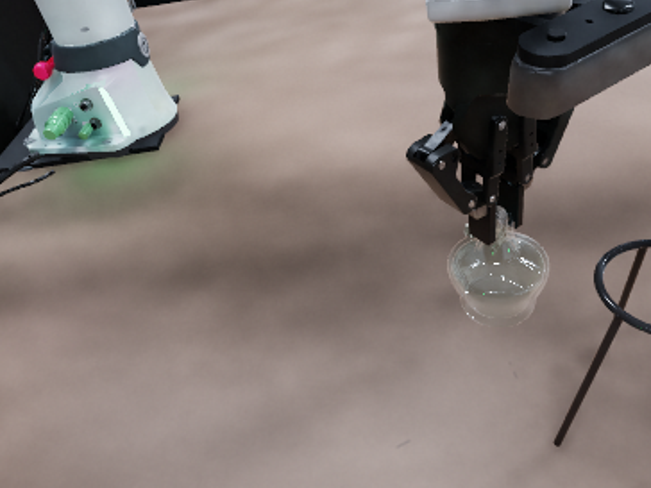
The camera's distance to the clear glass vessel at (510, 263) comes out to 43.0 cm.
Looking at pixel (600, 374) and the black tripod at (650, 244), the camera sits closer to the black tripod at (650, 244).
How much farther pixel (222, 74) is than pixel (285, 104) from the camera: 13.4 cm.
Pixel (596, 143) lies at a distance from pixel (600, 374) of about 34.2 cm.
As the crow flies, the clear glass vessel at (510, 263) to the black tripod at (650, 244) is 9.8 cm.
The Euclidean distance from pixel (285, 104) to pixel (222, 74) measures 20.0 cm.
